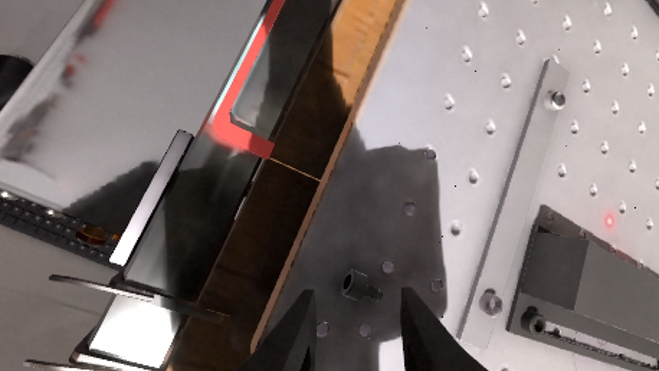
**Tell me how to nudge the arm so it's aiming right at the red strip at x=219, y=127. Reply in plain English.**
Relative to where the gripper currently aims, the red strip at x=219, y=127 lies 2.0 inches to the left and 1.6 inches up.

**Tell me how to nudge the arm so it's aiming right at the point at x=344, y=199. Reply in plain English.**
Relative to where the gripper currently aims, the point at x=344, y=199 lies 0.2 inches to the left and 0.5 inches up.

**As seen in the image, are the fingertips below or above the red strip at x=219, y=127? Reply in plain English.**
The fingertips appear below the red strip at x=219, y=127 in the image.

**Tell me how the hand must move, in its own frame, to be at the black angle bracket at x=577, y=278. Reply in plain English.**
The TCP reaches the black angle bracket at x=577, y=278 after a tool-frame translation of 3.5 inches to the right, 0.8 inches down and 1.2 inches forward.

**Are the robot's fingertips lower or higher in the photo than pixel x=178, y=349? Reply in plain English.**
In the photo, the robot's fingertips appear higher than pixel x=178, y=349.

